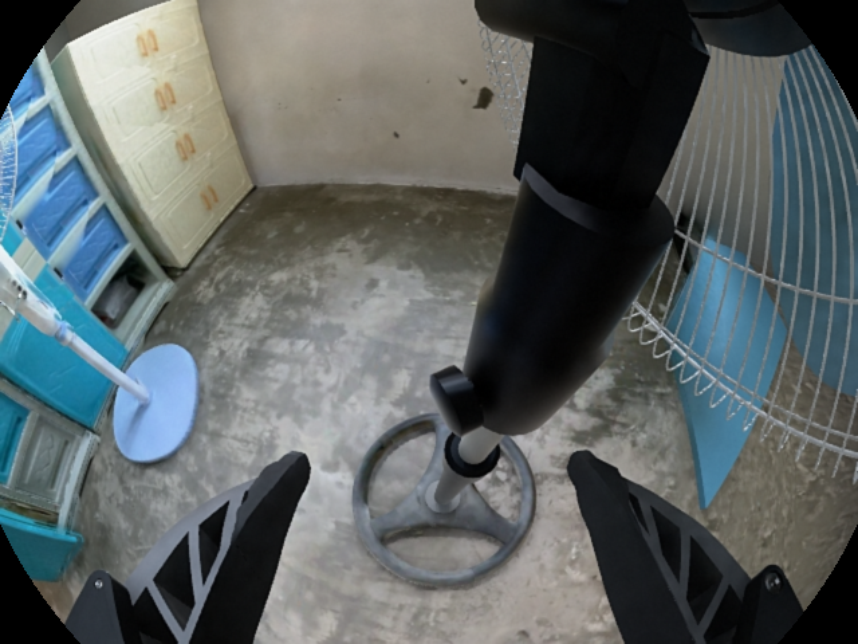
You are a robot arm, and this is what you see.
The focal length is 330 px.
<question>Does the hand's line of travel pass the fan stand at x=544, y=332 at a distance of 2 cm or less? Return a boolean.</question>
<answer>False</answer>
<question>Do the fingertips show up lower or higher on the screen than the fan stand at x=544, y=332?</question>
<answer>Lower</answer>
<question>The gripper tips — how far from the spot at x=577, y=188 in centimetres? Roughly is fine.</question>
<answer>9 cm</answer>
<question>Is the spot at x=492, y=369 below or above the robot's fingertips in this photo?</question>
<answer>Above</answer>
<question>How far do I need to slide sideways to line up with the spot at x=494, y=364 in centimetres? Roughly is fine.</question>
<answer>Right 2 cm</answer>
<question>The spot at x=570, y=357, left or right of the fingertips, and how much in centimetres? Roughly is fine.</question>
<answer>Right 4 cm</answer>
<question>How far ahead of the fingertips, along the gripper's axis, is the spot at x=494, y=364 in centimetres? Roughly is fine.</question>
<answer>3 cm</answer>
